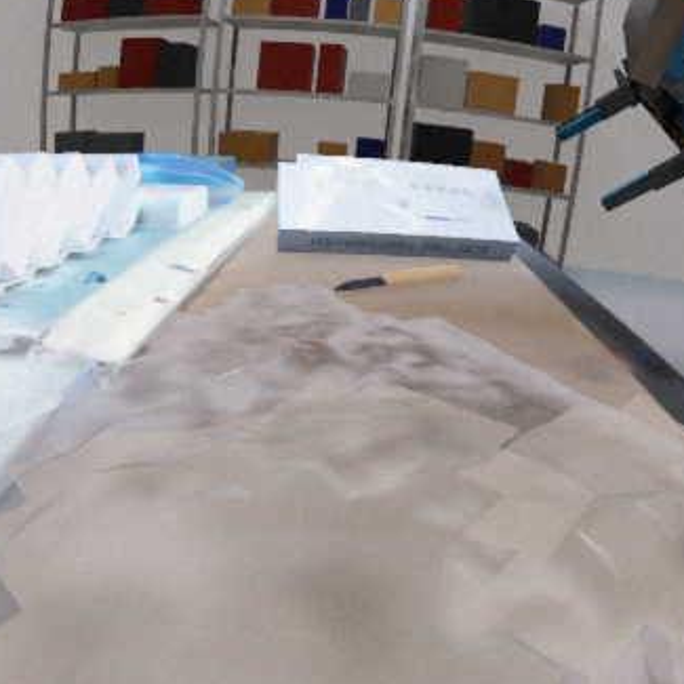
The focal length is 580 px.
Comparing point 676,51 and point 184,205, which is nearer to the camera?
point 676,51

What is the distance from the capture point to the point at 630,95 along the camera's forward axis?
0.477 meters

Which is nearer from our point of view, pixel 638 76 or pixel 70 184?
pixel 638 76

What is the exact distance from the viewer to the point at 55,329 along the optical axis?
0.901 feet

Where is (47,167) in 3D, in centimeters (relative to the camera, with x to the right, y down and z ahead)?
(-21.0, -12.0, 35.9)

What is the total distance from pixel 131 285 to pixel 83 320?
0.200ft

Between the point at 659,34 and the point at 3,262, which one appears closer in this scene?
the point at 659,34

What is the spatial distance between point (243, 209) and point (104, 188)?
0.169 meters

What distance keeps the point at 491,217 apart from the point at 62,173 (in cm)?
37.7

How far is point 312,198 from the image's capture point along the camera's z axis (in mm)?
498

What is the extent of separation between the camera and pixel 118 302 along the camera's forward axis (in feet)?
1.042

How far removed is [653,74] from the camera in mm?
56

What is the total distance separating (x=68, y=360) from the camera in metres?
0.260

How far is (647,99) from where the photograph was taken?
0.421 meters

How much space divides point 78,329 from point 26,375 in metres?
0.043

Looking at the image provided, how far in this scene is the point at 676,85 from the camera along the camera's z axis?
426 mm

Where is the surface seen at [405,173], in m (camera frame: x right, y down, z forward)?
(0.059, -0.163, 0.539)

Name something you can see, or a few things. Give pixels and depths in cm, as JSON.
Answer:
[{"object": "white product box", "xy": [344, 200], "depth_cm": 50.3}]
